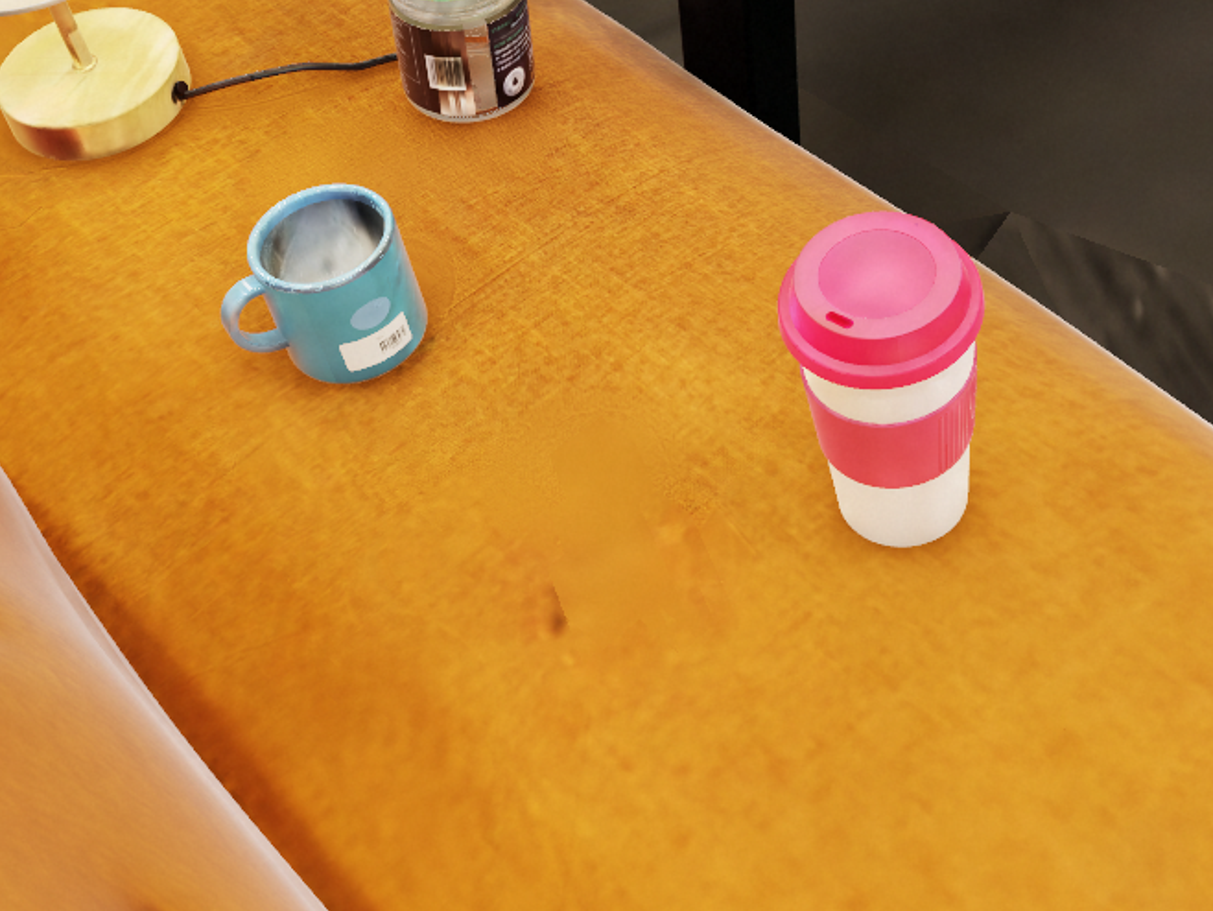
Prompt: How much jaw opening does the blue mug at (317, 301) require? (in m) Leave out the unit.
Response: 0.11

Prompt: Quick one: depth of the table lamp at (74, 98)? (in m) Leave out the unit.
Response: 1.31

